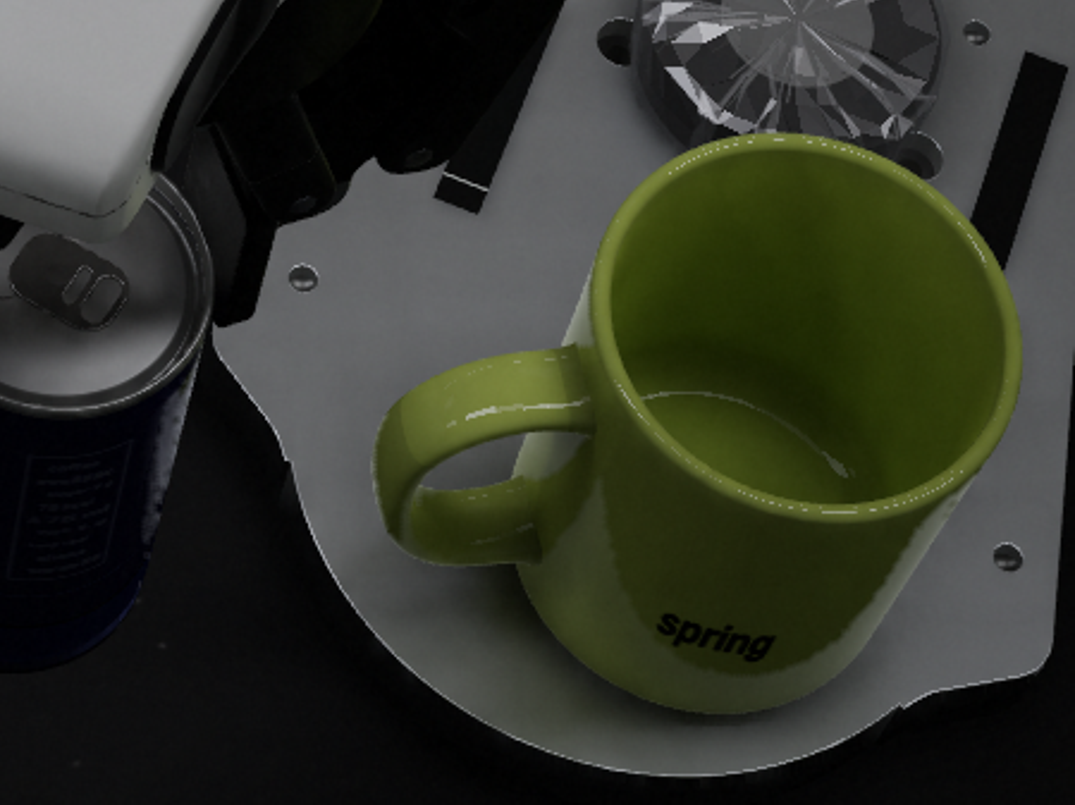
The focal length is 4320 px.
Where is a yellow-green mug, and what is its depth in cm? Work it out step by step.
Pixel: (760, 462)
Edges: (556, 634), (873, 152)
Apparent size = √((873 - 556)² + (634 - 152)²) = 577 px
Real size ≈ 12.0 cm
Depth = focal length × real size / apparent size = 4320 × 12.0 / 577 = 89.8 cm
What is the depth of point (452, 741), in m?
0.896
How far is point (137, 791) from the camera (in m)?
0.885
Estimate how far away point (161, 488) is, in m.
0.734
